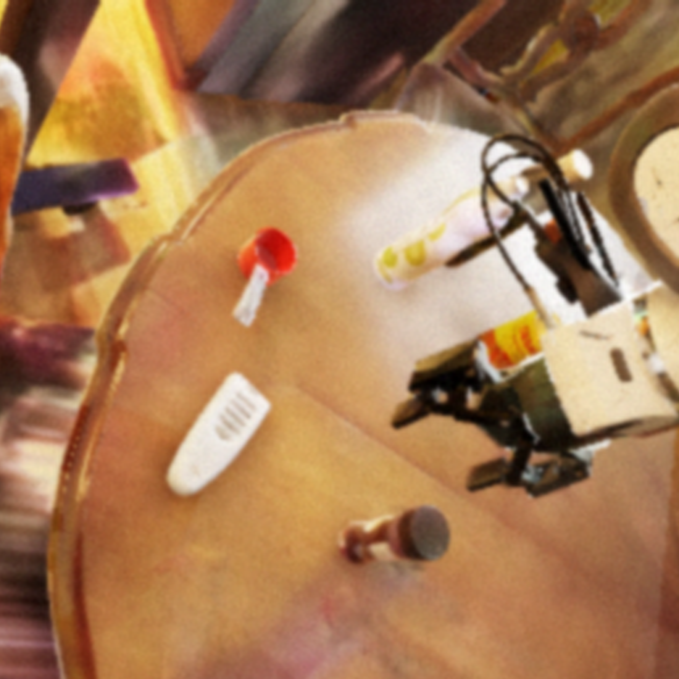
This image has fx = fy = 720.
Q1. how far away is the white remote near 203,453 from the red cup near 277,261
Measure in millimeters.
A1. around 243 millimetres

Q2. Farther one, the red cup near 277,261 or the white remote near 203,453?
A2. the red cup

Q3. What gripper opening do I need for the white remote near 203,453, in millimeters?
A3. around 47 millimetres

